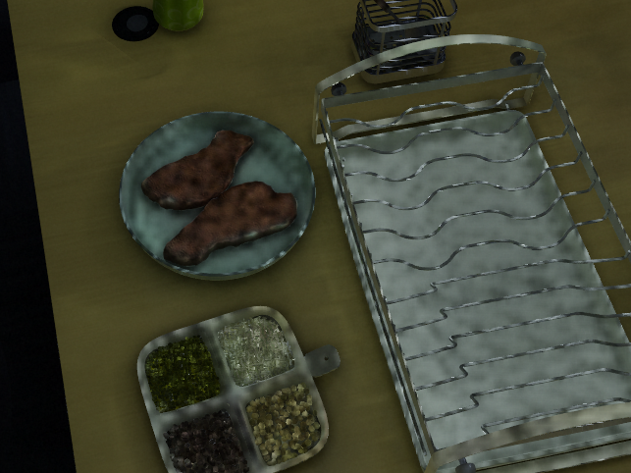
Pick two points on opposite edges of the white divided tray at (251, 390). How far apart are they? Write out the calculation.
Actual size ≈ 18.6 cm
Opposite edges: (152, 426), (340, 363)
Size in the image = sqrt((340 - 152)^2 + (426 - 363)^2) = 198 px
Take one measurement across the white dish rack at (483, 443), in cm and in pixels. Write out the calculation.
Actual size ≈ 26.2 cm
Opposite edges: (372, 297), (621, 222)
Size in the image = sqrt((621 - 372)^2 + (297 - 222)^2) = 260 px
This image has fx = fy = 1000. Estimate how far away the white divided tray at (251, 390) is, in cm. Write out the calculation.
Distance from the camera = focal length * actual size / size in the image = 1000 * 18.6 / 198 = 93.9 cm
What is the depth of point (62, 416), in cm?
172.6
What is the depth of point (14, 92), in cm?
214.8
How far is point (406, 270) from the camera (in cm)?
102.7
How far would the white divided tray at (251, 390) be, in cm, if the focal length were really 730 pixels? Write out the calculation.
Distance from the camera = focal length * actual size / size in the image = 730 * 18.6 / 198 = 68.6 cm
